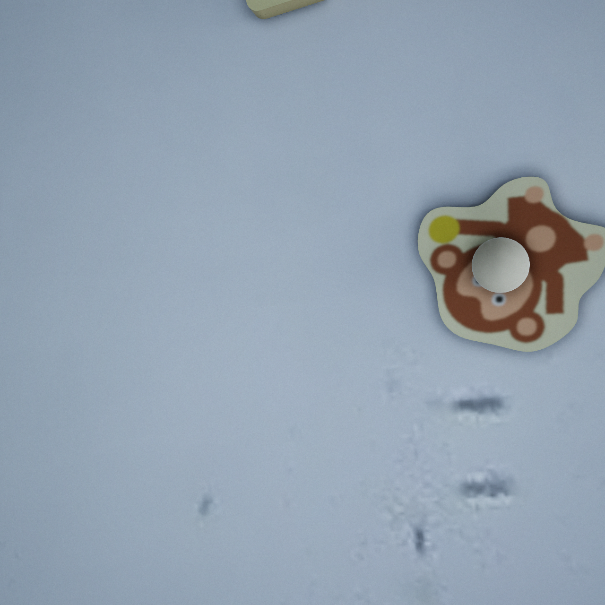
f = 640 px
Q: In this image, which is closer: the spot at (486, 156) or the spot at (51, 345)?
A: the spot at (486, 156)
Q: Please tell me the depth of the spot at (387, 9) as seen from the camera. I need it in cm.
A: 16.6cm
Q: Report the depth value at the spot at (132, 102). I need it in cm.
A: 18.7cm
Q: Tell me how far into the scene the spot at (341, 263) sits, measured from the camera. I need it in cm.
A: 16.9cm
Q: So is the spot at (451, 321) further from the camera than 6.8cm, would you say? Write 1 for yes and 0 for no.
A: 1
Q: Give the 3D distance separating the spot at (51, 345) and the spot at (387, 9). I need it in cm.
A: 13.5cm
